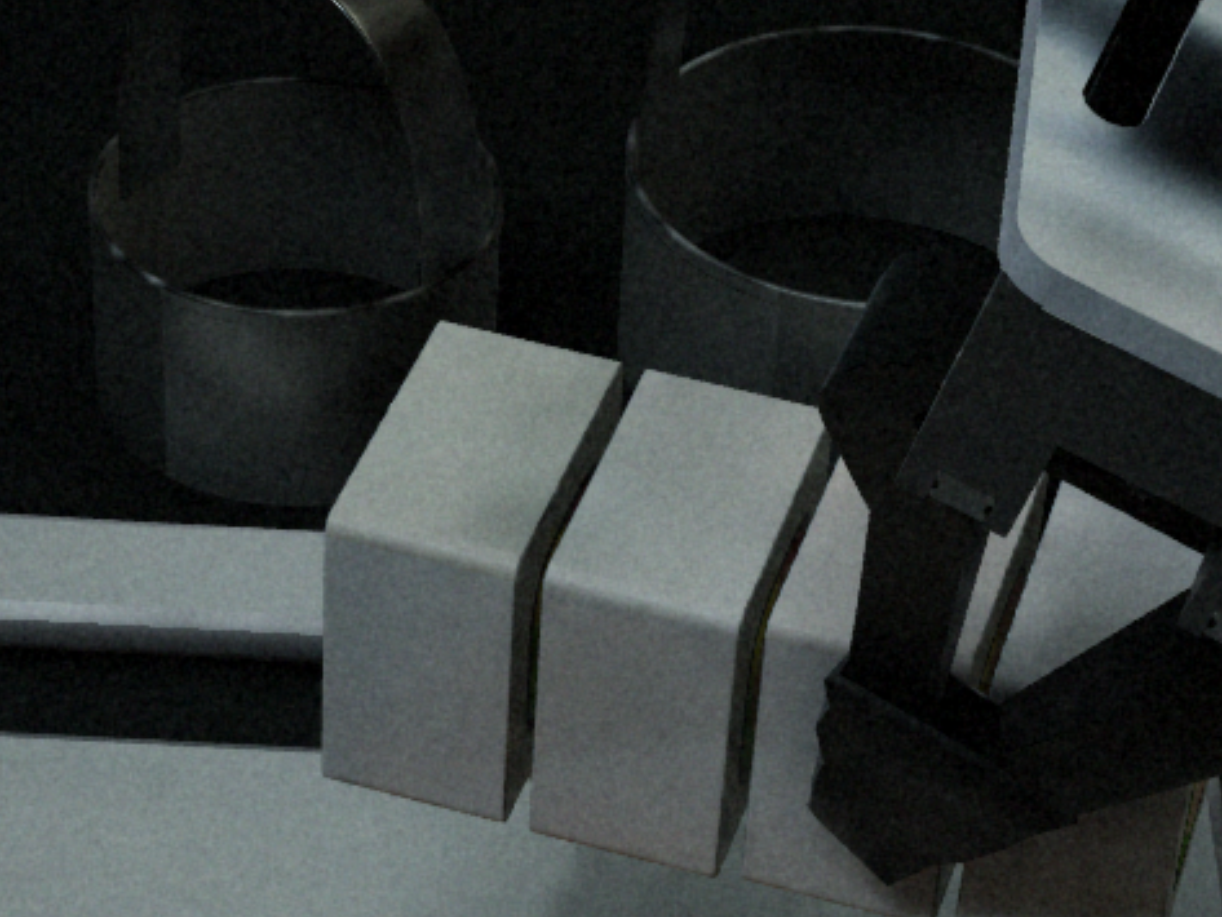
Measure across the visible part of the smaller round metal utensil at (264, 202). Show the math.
True size ≈ 5.7 cm
Edge pixels: (87, 202), (503, 202)
Size in pixels = 503 − 87 = 416 px
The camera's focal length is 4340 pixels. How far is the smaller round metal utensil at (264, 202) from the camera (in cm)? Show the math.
Distance = focal length × true size / size in pixels = 4340 × 5.7 / 416 = 59.5 cm
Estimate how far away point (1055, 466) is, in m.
0.368
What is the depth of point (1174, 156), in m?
0.333
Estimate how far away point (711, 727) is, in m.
0.438
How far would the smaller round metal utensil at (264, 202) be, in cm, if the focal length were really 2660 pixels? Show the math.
Distance = focal length × true size / size in pixels = 2660 × 5.7 / 416 = 36.4 cm
